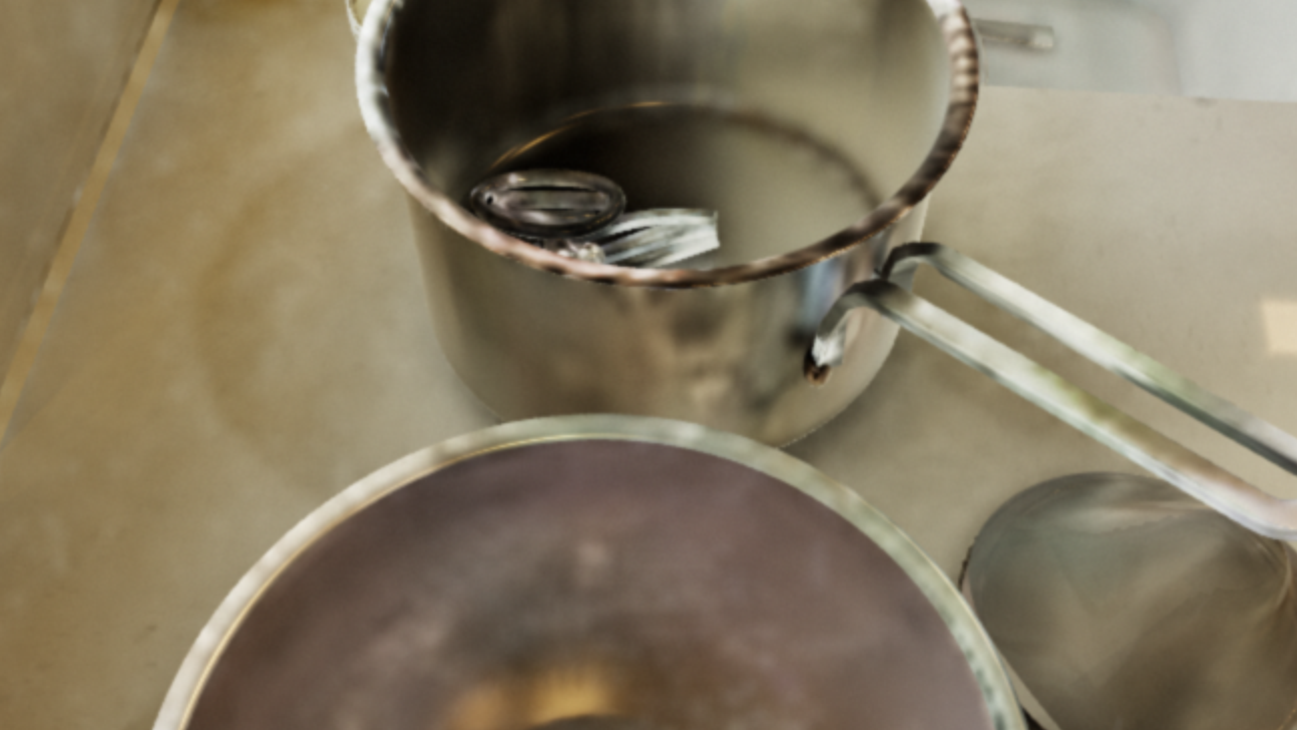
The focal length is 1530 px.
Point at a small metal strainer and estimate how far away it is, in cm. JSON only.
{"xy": [1097, 612], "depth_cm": 40.3}
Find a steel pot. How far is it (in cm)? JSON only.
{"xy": [652, 1], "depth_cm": 51.8}
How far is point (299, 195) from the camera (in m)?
0.539
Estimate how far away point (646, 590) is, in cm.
41.9
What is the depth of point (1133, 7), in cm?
92.7
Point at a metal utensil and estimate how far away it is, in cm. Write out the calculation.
Location: (672, 233)
Edges: (473, 188), (713, 248)
Apparent size = √((713 − 473)² + (248 − 188)²) = 247 px
Real size ≈ 8.3 cm
Depth = focal length × real size / apparent size = 1530 × 8.3 / 247 = 51.4 cm
